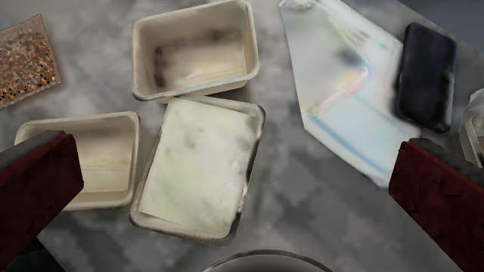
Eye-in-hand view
### Is the white paper sheets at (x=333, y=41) left or right of the robot hand? Format: JSON
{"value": "right"}

### Along the direction of approach, how far does the white paper sheets lie ahead of the tips (mm)? Format: JSON
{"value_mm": 366}

### Next target the empty beige tray at (x=202, y=39): what gripper-frame move gets the fingertips there (mm)? Format: JSON Positive means right and down and forward.
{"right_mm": -58, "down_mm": -21, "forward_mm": 384}

### How far must the end effector travel sideways and vertically to aim directly at the white food mixture at (x=200, y=166) (mm)? Format: JSON Use signs: + is right and down.
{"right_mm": -47, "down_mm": 119}

### sideways and vertical correction to aim the gripper at the surface at (x=411, y=242) (mm)? Format: JSON Positive means right and down.
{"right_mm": 221, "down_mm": 219}

### Left or right: which way must the jaws travel to line up with the black phone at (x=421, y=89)? Format: JSON
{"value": "right"}

### The surface at (x=263, y=143) sideways from the fingers: how far (mm)? Format: JSON Count right as positive.
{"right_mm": 35}

